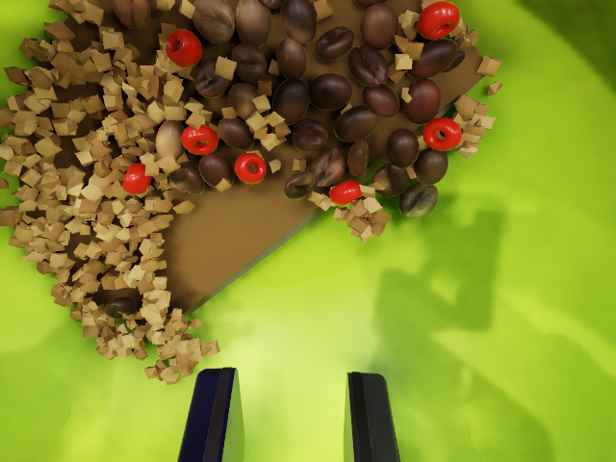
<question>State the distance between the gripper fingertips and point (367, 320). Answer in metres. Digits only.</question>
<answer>0.069</answer>
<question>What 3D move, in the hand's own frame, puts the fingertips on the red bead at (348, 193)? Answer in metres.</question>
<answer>right 0.012 / up 0.025 / forward 0.039</answer>
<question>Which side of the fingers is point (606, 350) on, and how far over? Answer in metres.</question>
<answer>right 0.072</answer>
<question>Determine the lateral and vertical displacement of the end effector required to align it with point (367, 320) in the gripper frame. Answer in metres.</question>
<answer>right 0.021 / down 0.027</answer>
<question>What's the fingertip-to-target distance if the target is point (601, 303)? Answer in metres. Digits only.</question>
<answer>0.077</answer>
